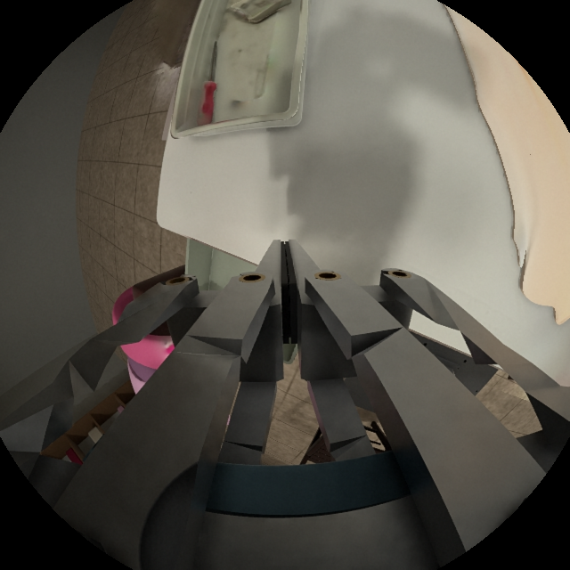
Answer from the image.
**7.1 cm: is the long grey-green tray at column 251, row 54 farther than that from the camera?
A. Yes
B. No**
A

